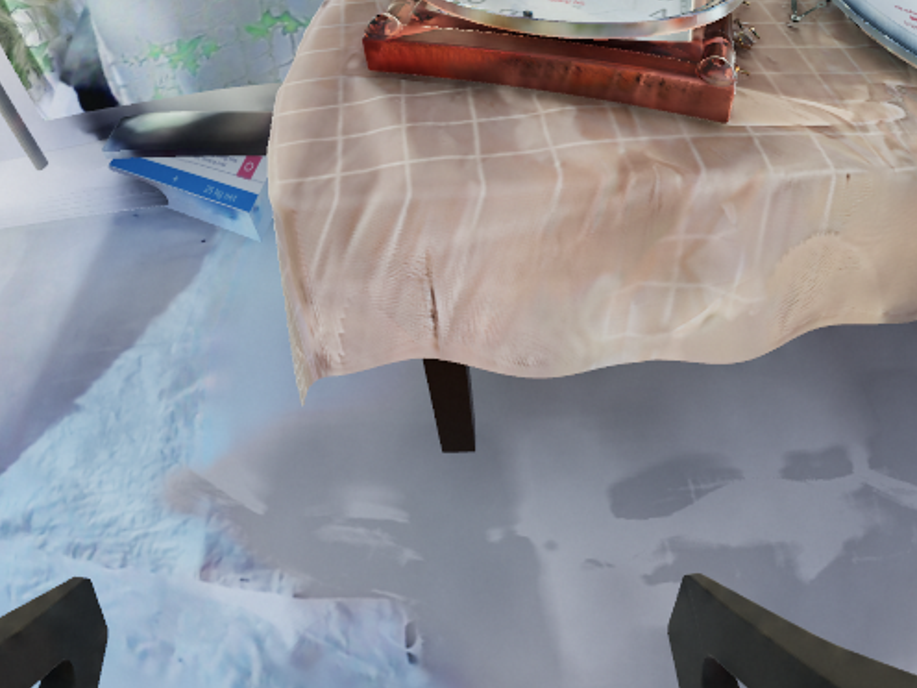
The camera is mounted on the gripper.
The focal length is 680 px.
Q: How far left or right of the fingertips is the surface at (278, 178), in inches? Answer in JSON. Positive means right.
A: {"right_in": -2.8}
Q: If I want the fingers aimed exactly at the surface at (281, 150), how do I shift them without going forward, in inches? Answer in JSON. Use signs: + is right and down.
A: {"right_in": -2.8, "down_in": -1.3}
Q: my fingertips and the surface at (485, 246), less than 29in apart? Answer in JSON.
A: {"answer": true}
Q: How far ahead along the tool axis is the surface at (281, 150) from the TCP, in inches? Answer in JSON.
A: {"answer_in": 14.5}
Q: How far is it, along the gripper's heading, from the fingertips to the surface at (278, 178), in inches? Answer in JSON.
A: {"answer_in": 13.7}
